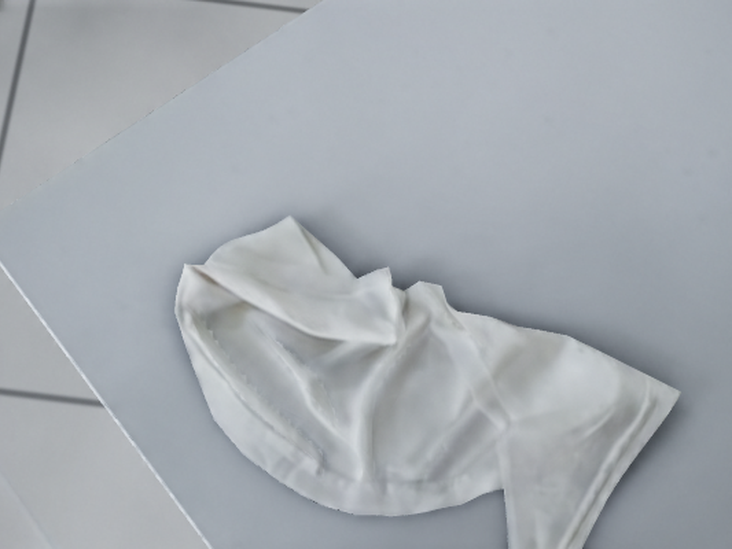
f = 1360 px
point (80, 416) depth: 1467 millimetres
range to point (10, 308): 1504 millimetres
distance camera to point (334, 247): 775 millimetres
